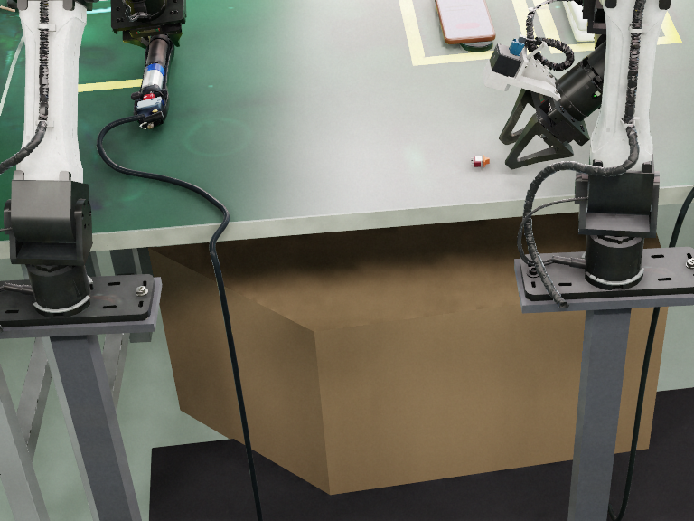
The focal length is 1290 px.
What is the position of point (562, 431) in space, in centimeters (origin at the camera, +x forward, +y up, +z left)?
(208.2, -27.4, -34.7)

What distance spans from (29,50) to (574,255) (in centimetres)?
64.5

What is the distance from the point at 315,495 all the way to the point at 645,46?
42.28 inches

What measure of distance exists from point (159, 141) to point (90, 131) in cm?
10.2

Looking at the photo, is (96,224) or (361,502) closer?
(96,224)

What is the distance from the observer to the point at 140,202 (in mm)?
1614

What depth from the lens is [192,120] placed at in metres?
1.75

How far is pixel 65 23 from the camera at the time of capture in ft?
4.56

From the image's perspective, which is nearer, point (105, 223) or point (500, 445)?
point (105, 223)

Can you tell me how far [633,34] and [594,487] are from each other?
64.8cm

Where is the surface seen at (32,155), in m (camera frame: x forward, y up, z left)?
(1.391, 0.113, 0.339)

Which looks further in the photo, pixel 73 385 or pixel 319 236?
pixel 319 236

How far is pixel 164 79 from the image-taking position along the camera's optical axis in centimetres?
179.9

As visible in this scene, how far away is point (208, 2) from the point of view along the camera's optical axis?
2002mm

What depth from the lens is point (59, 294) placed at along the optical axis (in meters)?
1.42

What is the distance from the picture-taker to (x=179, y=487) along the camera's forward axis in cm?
213.2

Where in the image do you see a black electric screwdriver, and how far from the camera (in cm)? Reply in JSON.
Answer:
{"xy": [153, 87], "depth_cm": 174.1}

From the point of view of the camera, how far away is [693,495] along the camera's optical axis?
2.06 m
